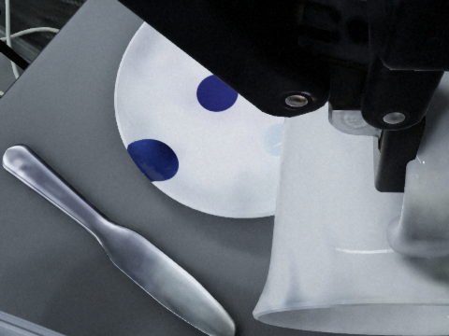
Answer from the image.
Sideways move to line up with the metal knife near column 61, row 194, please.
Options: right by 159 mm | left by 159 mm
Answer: left by 159 mm
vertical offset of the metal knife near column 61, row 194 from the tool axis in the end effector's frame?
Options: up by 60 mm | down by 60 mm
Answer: up by 60 mm
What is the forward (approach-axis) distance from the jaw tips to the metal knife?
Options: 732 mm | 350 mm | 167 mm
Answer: 167 mm
